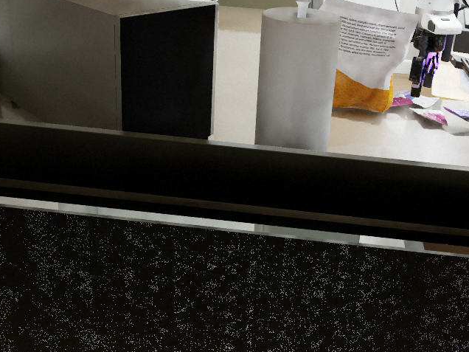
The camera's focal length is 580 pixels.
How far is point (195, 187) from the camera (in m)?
0.945
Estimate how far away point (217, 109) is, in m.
1.339
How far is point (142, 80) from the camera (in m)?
0.995
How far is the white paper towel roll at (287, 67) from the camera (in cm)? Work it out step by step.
True span ≈ 12.8 cm
Endpoints: (258, 65), (335, 72)
Apparent span = sqrt((335 - 258)^2 + (72 - 65)^2) = 77 px
Depth = focal length * true span / apparent span = 580 * 12.8 / 77 = 96.4 cm
